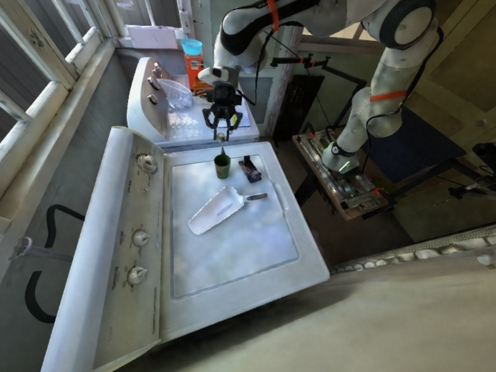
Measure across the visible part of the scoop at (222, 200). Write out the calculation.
True size ≈ 10.1 cm
Opposite edges: (218, 192), (230, 215)
Size in the image = √((230 - 218)² + (215 - 192)²) = 26 px
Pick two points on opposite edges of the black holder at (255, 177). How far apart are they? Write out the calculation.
True size ≈ 12.8 cm
Opposite edges: (244, 158), (257, 181)
Size in the image = √((257 - 244)² + (181 - 158)²) = 26 px
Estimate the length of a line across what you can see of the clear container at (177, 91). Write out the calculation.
True size ≈ 13.3 cm
Opposite edges: (166, 97), (186, 87)
Size in the image = √((186 - 166)² + (97 - 87)²) = 22 px
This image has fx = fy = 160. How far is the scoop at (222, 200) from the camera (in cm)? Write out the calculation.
Distance = focal length × true size / size in the image = 160 × 10.1 / 26 = 62.2 cm
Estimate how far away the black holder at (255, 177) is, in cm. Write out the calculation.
Distance = focal length × true size / size in the image = 160 × 12.8 / 26 = 78.8 cm
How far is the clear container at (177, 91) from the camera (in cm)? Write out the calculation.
Distance = focal length × true size / size in the image = 160 × 13.3 / 22 = 96.7 cm
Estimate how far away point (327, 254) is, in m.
1.490
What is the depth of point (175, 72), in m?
1.365
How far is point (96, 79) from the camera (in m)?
0.858
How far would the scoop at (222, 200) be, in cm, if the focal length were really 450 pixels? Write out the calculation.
Distance = focal length × true size / size in the image = 450 × 10.1 / 26 = 174.8 cm
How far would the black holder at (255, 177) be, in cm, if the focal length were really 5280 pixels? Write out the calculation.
Distance = focal length × true size / size in the image = 5280 × 12.8 / 26 = 2599.4 cm
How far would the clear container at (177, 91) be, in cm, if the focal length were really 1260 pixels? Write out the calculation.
Distance = focal length × true size / size in the image = 1260 × 13.3 / 22 = 761.7 cm
